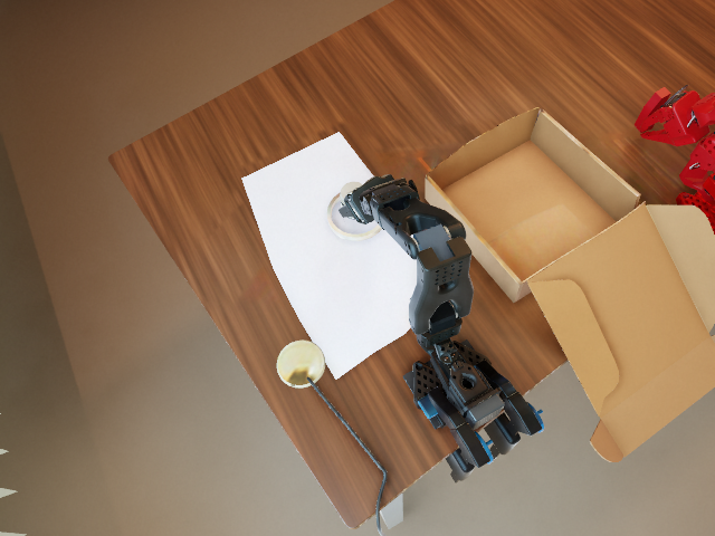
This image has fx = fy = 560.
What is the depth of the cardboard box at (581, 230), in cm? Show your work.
Real span ≈ 48.0 cm
Endpoints: (507, 119), (695, 400)
Span in the image = √((695 - 507)² + (400 - 119)²) = 338 px
Depth = focal length · real span / span in the image = 560 · 48.0 / 338 = 79.5 cm
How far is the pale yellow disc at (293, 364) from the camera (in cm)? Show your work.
Real span ≈ 6.5 cm
Endpoints: (277, 364), (325, 364)
Span in the image = 325 - 277 = 48 px
Depth = focal length · real span / span in the image = 560 · 6.5 / 48 = 75.8 cm
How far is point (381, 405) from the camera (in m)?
0.714
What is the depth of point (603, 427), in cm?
73.0
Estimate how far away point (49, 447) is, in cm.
147.8
